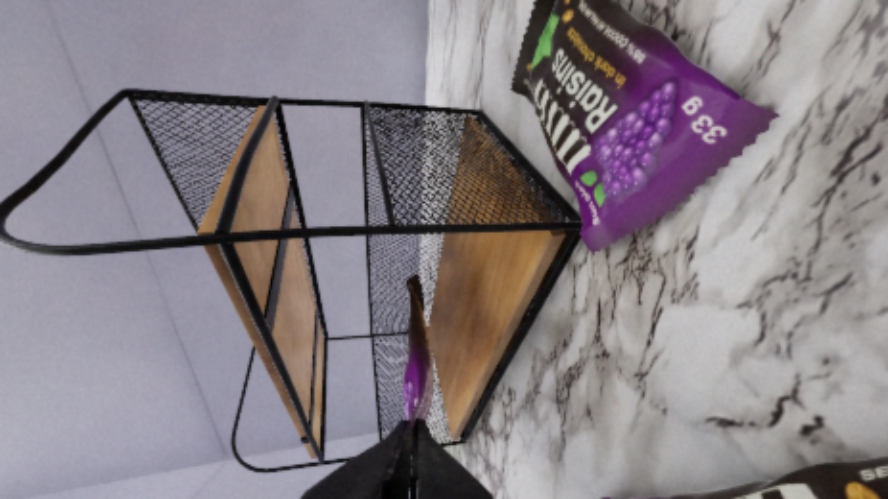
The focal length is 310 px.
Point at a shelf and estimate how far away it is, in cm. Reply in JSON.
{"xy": [470, 311], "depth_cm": 26.8}
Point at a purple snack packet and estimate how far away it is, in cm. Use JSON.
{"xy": [420, 375], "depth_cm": 15.6}
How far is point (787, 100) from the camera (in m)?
0.08
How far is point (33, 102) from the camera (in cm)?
35.7
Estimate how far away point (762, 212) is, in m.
0.09
